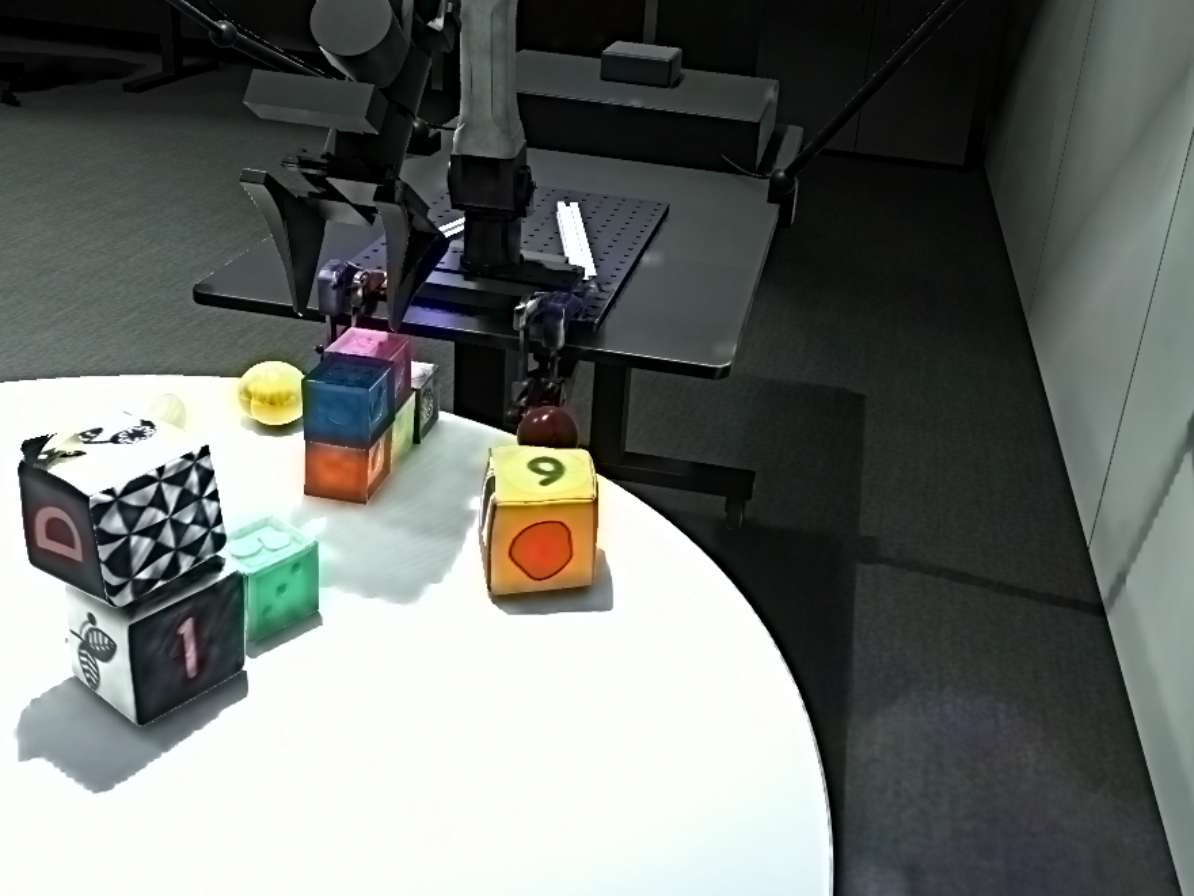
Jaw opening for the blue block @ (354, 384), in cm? 7.6 centimeters
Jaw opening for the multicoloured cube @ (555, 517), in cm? 8.8 centimeters
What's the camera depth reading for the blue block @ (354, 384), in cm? 95.3 centimeters
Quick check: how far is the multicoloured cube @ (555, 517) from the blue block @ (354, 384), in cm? 20.4 centimeters
